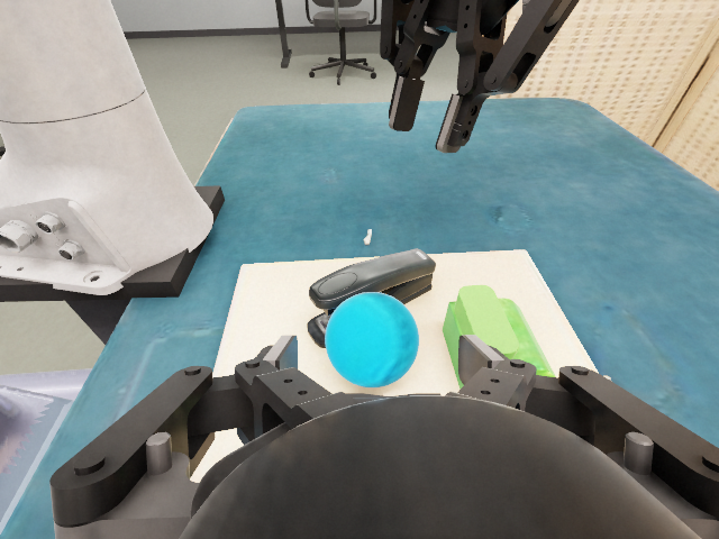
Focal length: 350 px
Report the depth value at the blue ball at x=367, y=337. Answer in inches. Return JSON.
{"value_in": 8.7}
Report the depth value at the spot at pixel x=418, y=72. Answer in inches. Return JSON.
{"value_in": 10.3}
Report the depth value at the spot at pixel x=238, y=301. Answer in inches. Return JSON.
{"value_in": 12.7}
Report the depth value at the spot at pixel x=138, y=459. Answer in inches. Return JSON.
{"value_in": 3.0}
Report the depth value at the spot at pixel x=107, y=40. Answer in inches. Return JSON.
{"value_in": 10.0}
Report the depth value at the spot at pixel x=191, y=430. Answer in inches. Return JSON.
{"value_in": 4.4}
